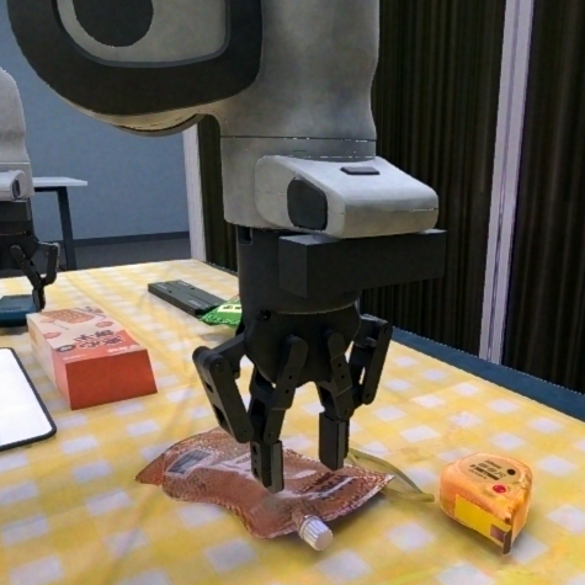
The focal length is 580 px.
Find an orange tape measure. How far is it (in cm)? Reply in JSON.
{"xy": [478, 477], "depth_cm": 41.8}
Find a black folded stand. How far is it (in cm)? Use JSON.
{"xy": [190, 293], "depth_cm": 100.5}
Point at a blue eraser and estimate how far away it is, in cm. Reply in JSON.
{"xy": [1, 313], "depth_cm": 81.5}
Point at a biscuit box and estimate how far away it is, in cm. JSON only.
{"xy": [83, 378], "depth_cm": 58.9}
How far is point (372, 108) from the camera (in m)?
1.405
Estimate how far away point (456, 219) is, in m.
1.226
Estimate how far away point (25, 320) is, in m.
0.825
